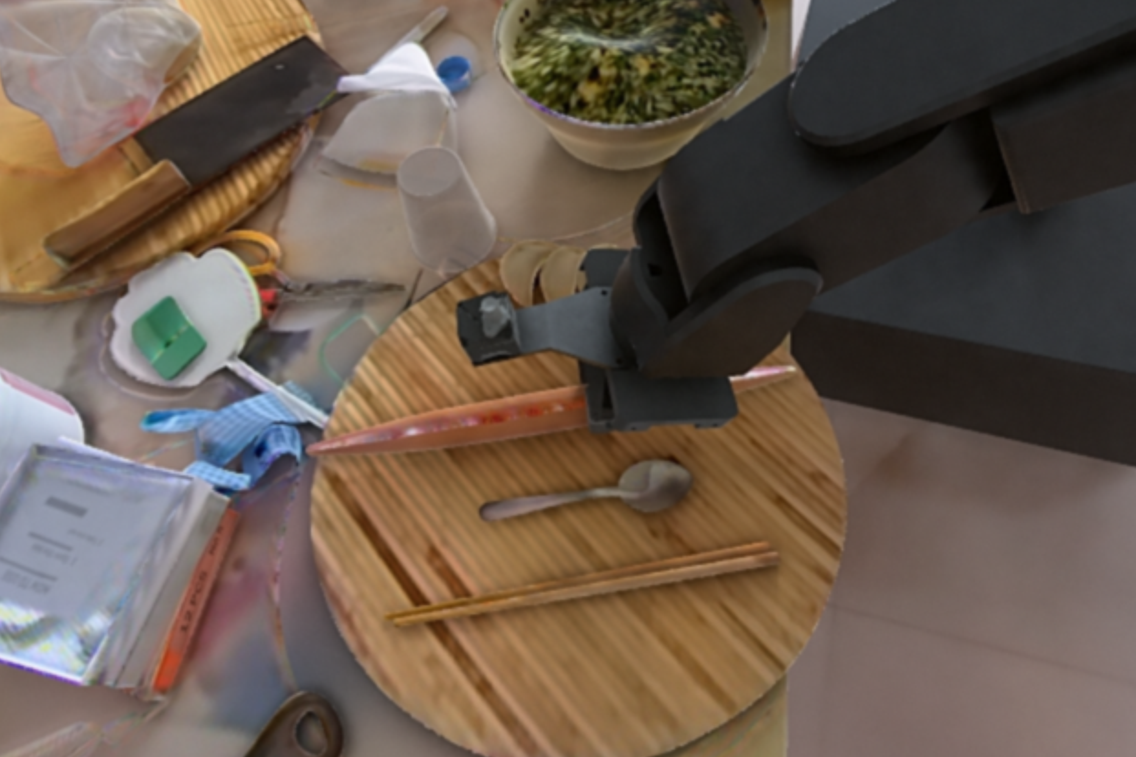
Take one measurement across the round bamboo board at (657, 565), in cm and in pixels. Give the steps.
Real size ≈ 31.6 cm
Opposite edges: (344, 640), (846, 521)
Size in the image = √((846 − 344)² + (640 − 521)²) = 516 px
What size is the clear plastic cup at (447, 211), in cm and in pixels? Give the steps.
Real size ≈ 9.4 cm
Opposite edges: (434, 146), (459, 270)
Size in the image = √((459 − 434)² + (270 − 146)²) = 126 px
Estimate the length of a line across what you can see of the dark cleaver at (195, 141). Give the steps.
Real size ≈ 30.2 cm
Opposite edges: (40, 240), (330, 56)
Size in the image = √((330 − 40)² + (240 − 56)²) = 343 px
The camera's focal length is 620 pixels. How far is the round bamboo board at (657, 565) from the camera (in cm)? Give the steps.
Distance from the camera = focal length × real size ÷ size in the image = 620 × 31.6 ÷ 516 = 38.0 cm
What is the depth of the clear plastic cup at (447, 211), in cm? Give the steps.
Distance from the camera = focal length × real size ÷ size in the image = 620 × 9.4 ÷ 126 = 46.3 cm
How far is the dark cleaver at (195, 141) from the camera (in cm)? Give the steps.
Distance from the camera = focal length × real size ÷ size in the image = 620 × 30.2 ÷ 343 = 54.6 cm
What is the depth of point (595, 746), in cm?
34.4
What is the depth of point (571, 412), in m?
0.390
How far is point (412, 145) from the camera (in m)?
0.531
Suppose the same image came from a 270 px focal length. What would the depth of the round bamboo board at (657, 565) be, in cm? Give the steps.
Distance from the camera = focal length × real size ÷ size in the image = 270 × 31.6 ÷ 516 = 16.5 cm
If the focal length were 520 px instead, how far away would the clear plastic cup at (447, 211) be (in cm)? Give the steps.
Distance from the camera = focal length × real size ÷ size in the image = 520 × 9.4 ÷ 126 = 38.8 cm
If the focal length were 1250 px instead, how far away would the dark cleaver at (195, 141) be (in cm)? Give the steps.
Distance from the camera = focal length × real size ÷ size in the image = 1250 × 30.2 ÷ 343 = 110.1 cm
